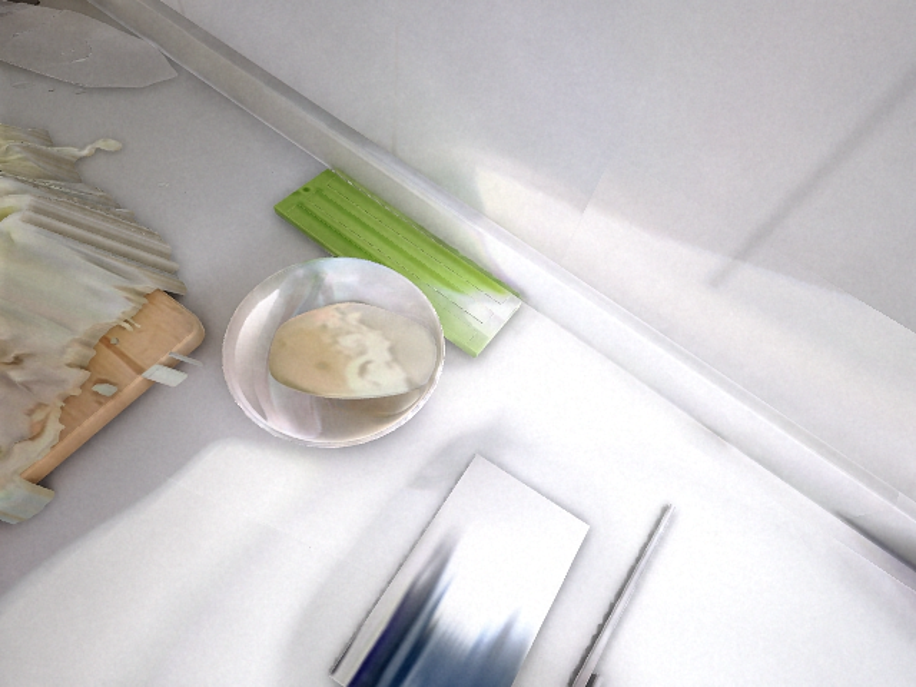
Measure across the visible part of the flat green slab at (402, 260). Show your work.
Real size ≈ 24.5 cm
Edge pixels: (302, 187), (499, 330)
Apparent size = √((499 - 302)² + (330 - 187)²) = 243 px
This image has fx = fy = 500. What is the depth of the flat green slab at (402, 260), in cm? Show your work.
Distance = focal length × real size / apparent size = 500 × 24.5 / 243 = 50.4 cm
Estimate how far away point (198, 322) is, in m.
0.411
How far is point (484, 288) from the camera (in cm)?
47.2
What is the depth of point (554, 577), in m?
0.364
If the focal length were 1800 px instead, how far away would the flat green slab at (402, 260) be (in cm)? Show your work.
Distance = focal length × real size / apparent size = 1800 × 24.5 / 243 = 181.5 cm
